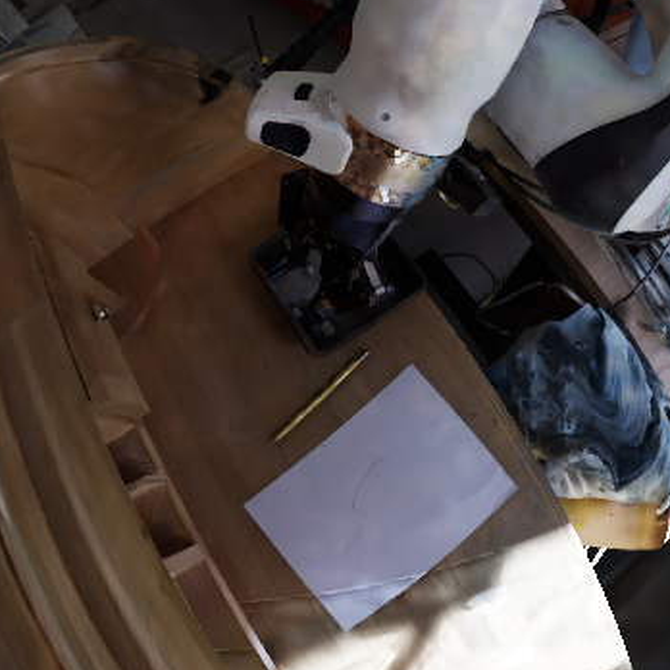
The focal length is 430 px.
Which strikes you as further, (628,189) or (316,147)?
(316,147)

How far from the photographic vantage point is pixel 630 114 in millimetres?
167

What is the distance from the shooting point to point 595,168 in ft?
0.604

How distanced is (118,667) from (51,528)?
7.3 centimetres

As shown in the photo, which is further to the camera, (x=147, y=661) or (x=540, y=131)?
(x=540, y=131)

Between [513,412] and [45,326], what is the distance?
60.2 centimetres

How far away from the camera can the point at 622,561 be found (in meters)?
1.068

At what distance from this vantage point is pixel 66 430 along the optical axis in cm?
18.2

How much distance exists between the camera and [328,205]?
0.287 metres

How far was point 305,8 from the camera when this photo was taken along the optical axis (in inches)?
65.12

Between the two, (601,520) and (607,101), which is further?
(601,520)

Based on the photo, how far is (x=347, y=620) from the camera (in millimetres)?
467

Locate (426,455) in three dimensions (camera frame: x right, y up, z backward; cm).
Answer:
(11.8, -14.7, -52.3)

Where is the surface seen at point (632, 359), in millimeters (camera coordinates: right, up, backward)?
(399, -33, -488)

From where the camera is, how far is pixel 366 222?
291 millimetres

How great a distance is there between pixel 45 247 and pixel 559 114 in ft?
1.458

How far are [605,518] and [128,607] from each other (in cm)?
68.5
